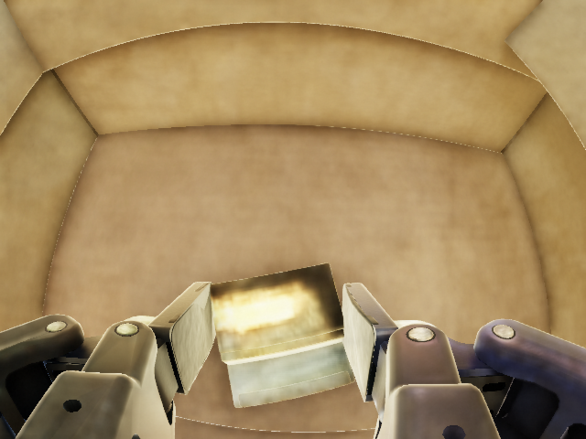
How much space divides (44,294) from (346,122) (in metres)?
0.23

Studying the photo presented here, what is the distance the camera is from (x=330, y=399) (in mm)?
100

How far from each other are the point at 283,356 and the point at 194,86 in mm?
151

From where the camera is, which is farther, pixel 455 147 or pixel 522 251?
pixel 455 147

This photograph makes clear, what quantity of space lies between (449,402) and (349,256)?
111 mm

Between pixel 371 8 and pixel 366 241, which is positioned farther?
pixel 366 241

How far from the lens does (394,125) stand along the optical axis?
0.17 m

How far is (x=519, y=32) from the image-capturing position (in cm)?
7.4

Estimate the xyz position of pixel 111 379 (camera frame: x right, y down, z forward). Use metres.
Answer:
(-0.024, 0.021, 0.025)

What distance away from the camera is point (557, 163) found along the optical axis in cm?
11.1

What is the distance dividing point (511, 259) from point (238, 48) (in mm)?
206

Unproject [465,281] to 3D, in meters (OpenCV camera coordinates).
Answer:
(0.097, 0.035, 0.125)

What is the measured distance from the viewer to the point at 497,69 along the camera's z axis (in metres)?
0.11

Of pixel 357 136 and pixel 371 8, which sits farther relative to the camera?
pixel 357 136

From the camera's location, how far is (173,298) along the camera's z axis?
0.392 ft

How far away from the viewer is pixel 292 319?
8.3 cm

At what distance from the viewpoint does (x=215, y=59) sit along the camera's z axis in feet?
0.40
